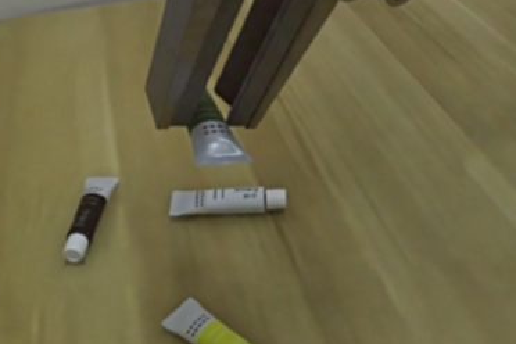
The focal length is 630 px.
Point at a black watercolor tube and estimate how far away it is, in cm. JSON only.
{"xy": [96, 199], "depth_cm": 34.9}
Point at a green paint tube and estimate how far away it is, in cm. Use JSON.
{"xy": [215, 139], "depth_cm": 21.3}
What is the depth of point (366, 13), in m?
0.54
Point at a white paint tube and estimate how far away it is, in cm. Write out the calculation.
Location: (243, 196)
Opposite edges: (170, 203), (266, 199)
Span in the image = √((266 - 170)² + (203 - 199)²) = 96 px
True span ≈ 5.4 cm
Depth = focal length · true span / span in the image = 630 · 5.4 / 96 = 35.4 cm
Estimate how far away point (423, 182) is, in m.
0.36
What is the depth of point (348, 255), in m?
0.32
